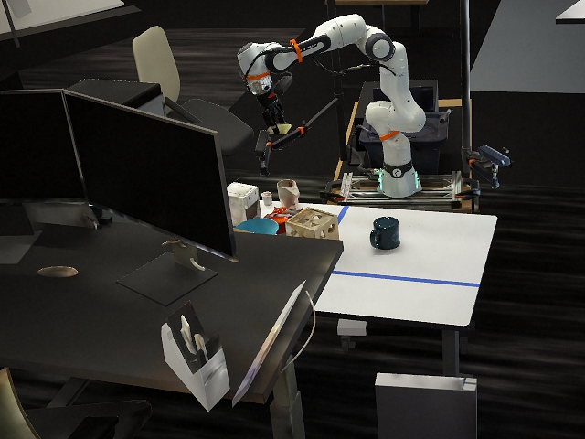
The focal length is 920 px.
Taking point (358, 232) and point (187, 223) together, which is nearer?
point (187, 223)

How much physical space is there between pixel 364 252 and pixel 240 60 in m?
0.856

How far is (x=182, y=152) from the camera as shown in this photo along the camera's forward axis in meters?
2.298

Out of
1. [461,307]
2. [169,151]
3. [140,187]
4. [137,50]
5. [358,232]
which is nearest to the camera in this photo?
[169,151]

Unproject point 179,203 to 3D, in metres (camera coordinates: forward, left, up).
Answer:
(2.403, 0.295, 0.042)

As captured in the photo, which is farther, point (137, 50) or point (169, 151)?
point (137, 50)

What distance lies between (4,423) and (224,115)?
10.386 feet

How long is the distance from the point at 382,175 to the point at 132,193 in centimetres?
152.1

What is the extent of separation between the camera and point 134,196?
253.8 centimetres

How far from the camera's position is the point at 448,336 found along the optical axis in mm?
3456

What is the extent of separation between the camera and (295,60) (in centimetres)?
337.7

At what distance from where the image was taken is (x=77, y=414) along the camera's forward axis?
314.0 centimetres

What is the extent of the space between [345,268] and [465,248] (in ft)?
1.501

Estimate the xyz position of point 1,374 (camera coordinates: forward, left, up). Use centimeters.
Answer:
(235.4, 74.7, -39.7)

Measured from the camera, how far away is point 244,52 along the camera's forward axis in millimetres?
3408

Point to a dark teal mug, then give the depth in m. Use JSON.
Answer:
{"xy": [390, 228], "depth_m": 3.430}

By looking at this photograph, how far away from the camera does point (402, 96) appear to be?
3600 mm

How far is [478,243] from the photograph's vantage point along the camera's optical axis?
3.446 m

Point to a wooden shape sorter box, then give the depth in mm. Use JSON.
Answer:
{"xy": [299, 229], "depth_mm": 3411}
